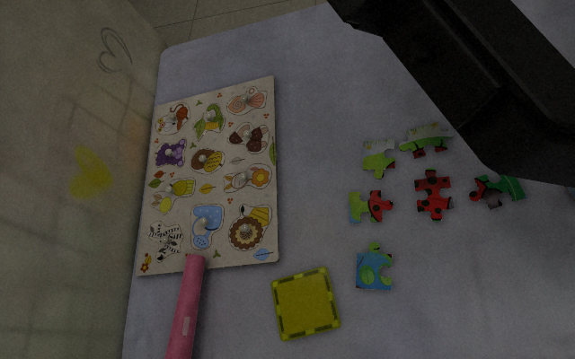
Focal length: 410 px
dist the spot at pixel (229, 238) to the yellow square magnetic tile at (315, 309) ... 15.3 cm.
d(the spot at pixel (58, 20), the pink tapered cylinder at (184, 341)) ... 45.3 cm.
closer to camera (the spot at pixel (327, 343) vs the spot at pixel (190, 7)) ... The spot at pixel (327, 343).
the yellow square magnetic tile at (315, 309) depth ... 48.3 cm.
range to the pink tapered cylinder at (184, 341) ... 49.2 cm.
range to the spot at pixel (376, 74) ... 58.4 cm.
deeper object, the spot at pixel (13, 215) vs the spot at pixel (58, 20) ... The spot at pixel (58, 20).
